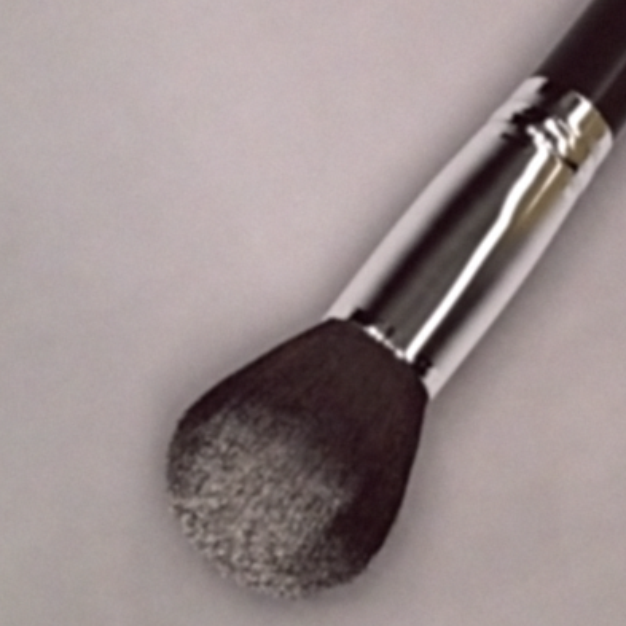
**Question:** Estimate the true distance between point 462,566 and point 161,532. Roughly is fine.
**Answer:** about 4 cm

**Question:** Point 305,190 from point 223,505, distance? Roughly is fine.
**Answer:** about 6 cm

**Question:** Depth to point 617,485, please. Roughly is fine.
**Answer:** about 45 cm

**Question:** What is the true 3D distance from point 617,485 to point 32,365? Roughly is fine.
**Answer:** about 9 cm

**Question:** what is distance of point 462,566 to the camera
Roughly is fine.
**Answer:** about 44 cm

